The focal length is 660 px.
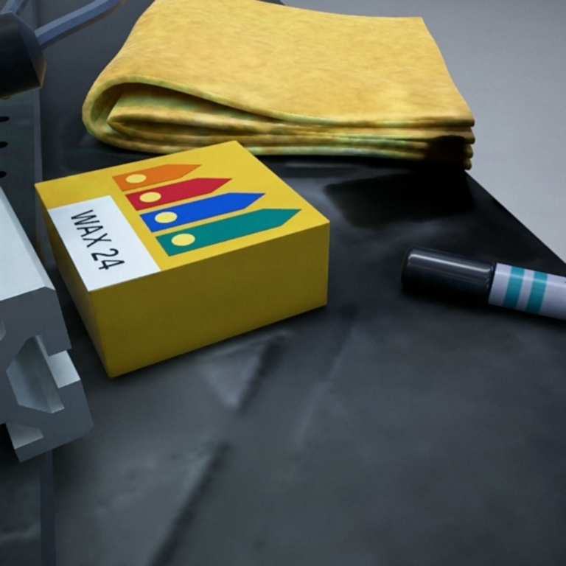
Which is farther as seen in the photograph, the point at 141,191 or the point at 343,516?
the point at 141,191

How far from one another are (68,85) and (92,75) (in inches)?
0.67

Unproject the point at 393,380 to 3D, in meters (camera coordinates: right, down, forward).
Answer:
(0.029, 0.025, 0.170)

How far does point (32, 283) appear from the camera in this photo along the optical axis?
0.117 m

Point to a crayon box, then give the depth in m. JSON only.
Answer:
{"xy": [148, 224], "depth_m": 0.175}

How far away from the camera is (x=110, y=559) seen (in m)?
0.131

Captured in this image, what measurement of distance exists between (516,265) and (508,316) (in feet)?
0.087

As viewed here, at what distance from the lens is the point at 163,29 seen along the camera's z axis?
0.317 meters

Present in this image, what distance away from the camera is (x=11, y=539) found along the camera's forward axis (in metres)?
0.121

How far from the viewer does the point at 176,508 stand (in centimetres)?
14.0

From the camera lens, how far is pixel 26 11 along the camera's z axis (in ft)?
1.310

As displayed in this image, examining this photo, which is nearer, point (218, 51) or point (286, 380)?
point (286, 380)

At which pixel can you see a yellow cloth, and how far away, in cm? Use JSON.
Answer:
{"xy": [178, 65], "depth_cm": 28.0}

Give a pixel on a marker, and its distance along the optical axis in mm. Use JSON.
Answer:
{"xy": [423, 268], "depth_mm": 191}

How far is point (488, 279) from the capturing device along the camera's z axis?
186mm

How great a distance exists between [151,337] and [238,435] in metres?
0.035

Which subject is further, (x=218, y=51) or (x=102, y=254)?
(x=218, y=51)

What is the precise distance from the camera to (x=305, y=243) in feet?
0.577

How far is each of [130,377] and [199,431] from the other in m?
0.027

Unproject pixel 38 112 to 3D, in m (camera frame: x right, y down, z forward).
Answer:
(-0.112, -0.079, 0.302)
